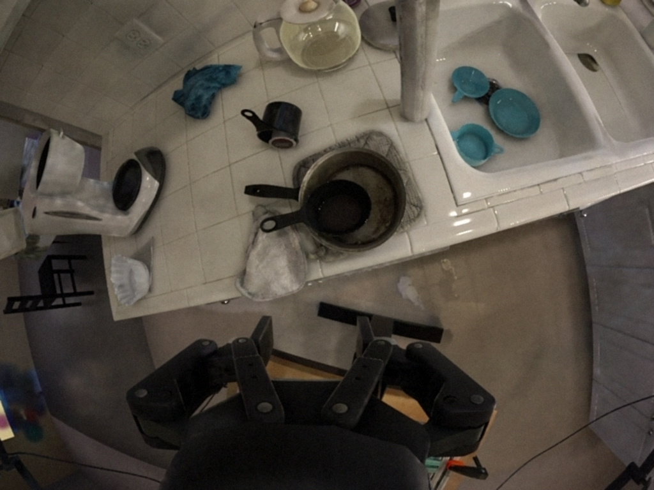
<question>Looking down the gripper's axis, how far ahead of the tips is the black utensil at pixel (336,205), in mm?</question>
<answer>297 mm</answer>
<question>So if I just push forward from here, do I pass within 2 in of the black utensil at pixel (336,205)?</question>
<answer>no</answer>
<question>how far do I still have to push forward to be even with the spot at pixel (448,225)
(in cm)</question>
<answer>26 cm</answer>
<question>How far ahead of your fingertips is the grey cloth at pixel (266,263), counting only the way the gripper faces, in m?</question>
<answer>0.31 m</answer>
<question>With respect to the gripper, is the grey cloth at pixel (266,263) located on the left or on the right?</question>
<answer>left</answer>
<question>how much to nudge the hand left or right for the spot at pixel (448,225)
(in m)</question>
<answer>right: 0.21 m</answer>
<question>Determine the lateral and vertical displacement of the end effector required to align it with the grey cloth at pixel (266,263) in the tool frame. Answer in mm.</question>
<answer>left: 99 mm and down: 18 mm</answer>
